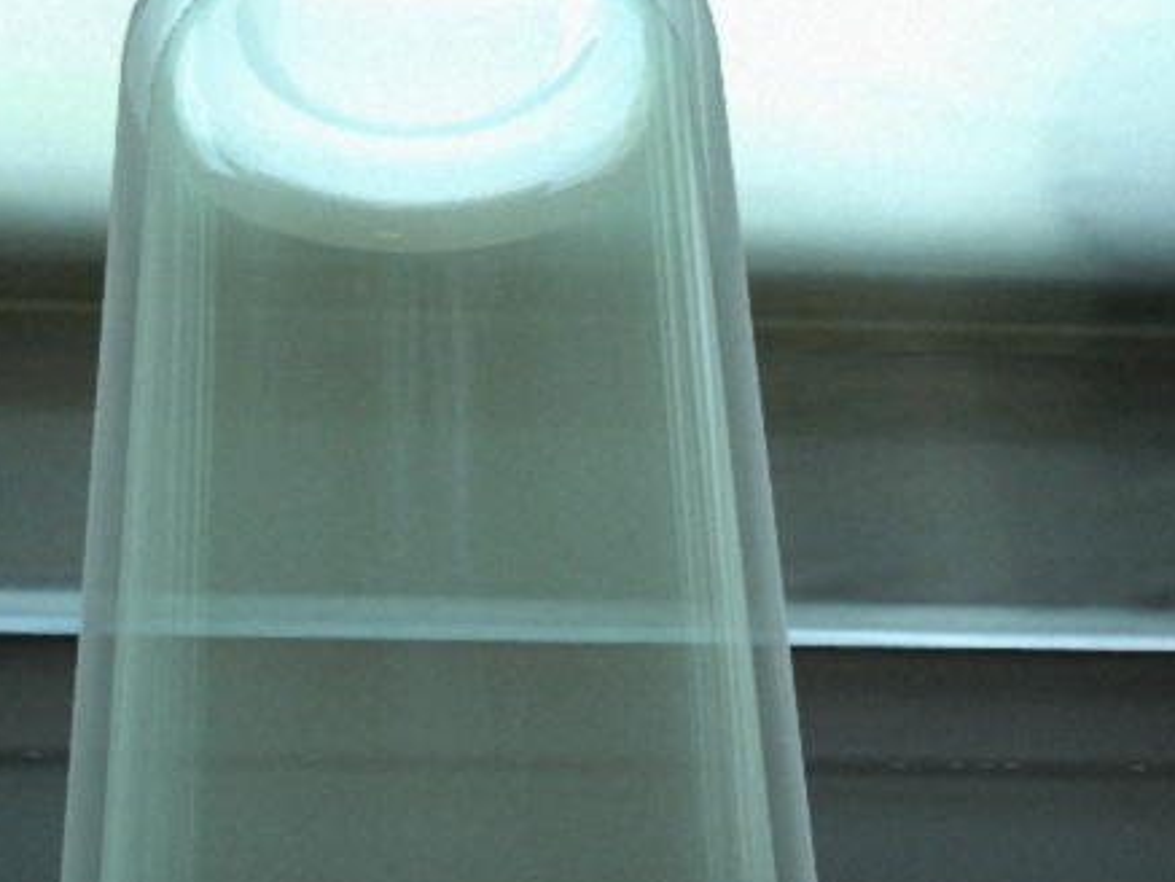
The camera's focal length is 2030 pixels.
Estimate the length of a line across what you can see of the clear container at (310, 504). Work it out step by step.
Actual span ≈ 3.9 cm
Edges: (96, 406), (760, 406)
Span in the image = 760 - 96 = 664 px
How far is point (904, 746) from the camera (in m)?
0.184
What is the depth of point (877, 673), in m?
0.188
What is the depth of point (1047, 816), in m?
0.182
